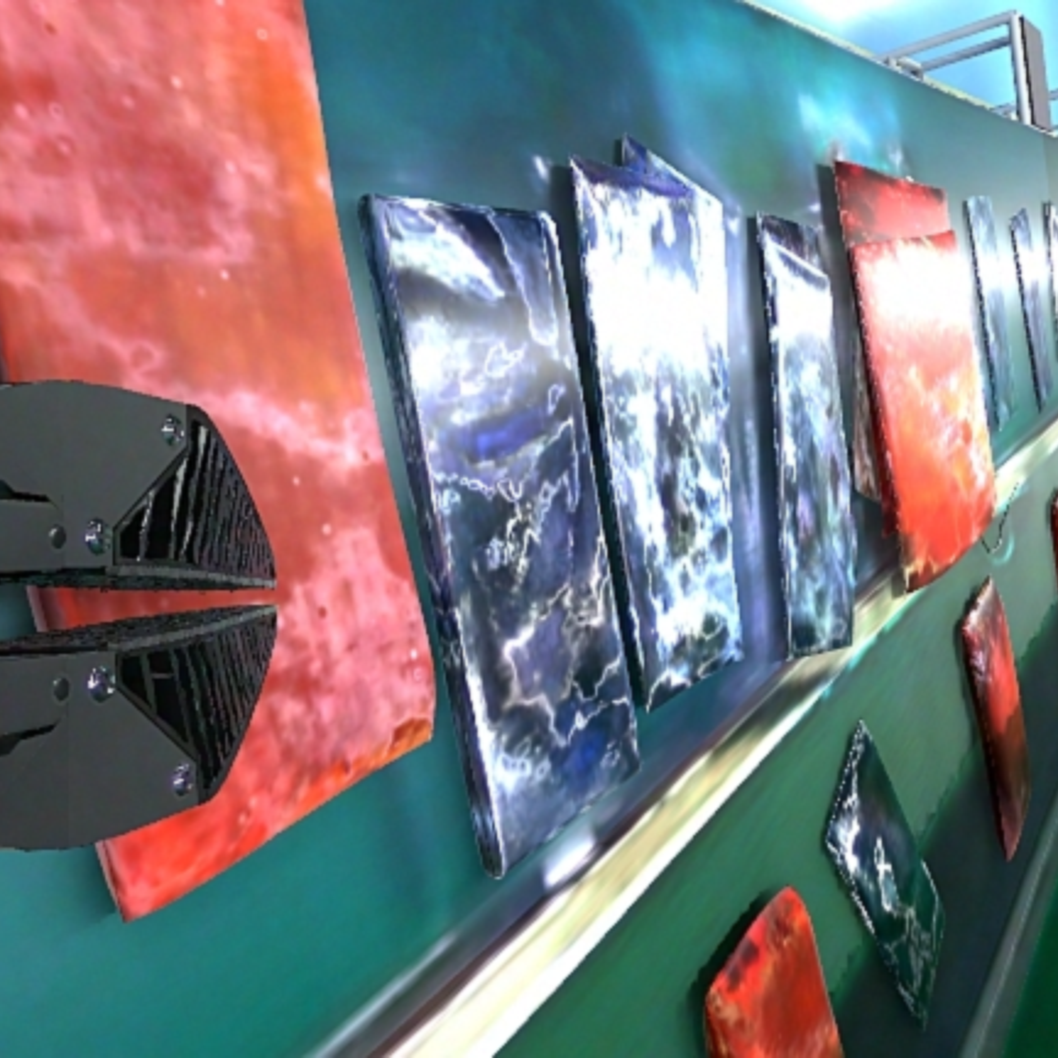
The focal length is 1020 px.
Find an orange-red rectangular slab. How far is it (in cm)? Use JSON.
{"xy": [902, 373], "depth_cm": 59.0}
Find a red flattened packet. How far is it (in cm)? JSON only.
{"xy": [762, 1012], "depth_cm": 40.5}
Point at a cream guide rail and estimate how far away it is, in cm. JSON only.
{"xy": [554, 944], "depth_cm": 31.4}
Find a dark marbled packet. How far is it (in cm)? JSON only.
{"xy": [868, 870], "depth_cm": 54.3}
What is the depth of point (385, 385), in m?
0.28
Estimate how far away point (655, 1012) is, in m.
0.38
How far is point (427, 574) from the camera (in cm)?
28.6
